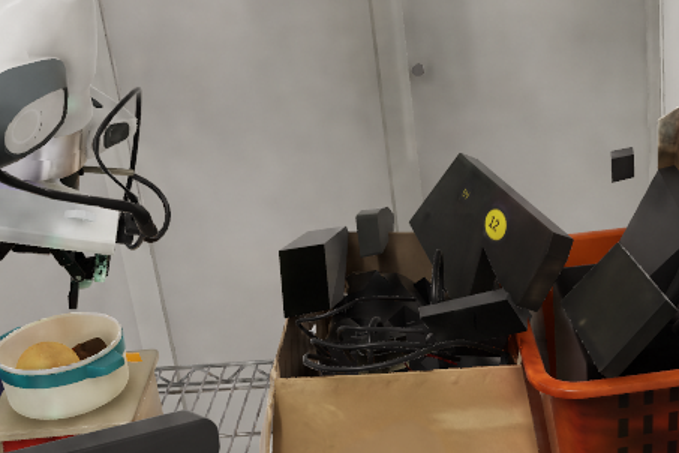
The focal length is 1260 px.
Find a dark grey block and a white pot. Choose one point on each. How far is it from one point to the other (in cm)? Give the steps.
Dark grey block: at (378, 222), depth ≈ 128.7 cm
White pot: at (72, 386), depth ≈ 122.2 cm
Gap across the image ≈ 33.4 cm
Depth gap = 128.7 − 122.2 = 6.5 cm
Total distance = √(gap across the image² + depth gap²) = √(33.4² + 6.5²) = 34.0 cm
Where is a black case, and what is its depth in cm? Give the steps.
Pixel: (603, 303)
Edge pixels: (583, 344), (649, 277)
Size in the image = √((649 − 583)² + (344 − 277)²) = 94 px
Physical size ≈ 7.8 cm
Depth = focal length × physical size ÷ size in the image = 1260 × 7.8 ÷ 94 = 104.6 cm
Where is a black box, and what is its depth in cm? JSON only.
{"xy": [303, 270], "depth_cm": 113.0}
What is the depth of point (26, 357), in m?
1.234
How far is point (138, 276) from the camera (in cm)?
206.8
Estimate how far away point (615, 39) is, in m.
1.917
